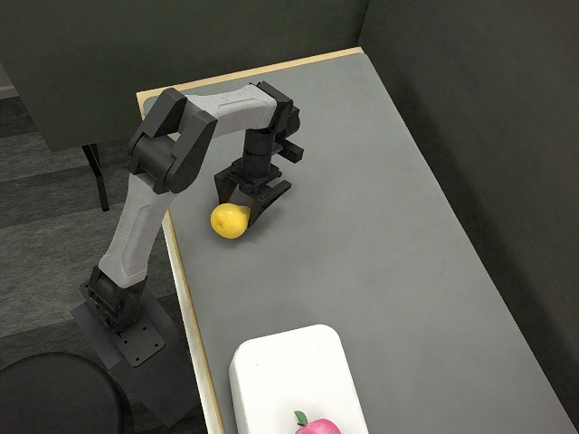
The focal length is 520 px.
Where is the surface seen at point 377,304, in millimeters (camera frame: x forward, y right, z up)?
(1024, 175, -173)

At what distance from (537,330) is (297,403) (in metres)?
0.707

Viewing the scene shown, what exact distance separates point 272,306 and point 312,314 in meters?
0.079

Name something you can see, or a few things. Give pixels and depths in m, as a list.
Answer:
- yellow pear [226, 225]: 1.024 m

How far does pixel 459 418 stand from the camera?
0.927 metres

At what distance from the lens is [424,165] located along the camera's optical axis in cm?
119.8

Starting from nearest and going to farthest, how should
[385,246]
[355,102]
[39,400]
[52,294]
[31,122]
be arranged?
[385,246] < [355,102] < [39,400] < [52,294] < [31,122]

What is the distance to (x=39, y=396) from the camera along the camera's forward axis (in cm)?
143.3

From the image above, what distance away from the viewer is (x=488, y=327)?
1.014 m

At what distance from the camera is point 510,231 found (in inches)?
48.83

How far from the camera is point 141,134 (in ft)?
2.445

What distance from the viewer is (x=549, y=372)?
123.2cm

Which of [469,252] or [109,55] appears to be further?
[109,55]

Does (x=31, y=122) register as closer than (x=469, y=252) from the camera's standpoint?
No

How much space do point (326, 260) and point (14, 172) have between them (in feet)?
5.028

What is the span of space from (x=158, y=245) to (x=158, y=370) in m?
0.845

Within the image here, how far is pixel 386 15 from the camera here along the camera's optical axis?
5.113 feet

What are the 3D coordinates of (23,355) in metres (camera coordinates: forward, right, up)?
(1.693, -0.872, -0.455)
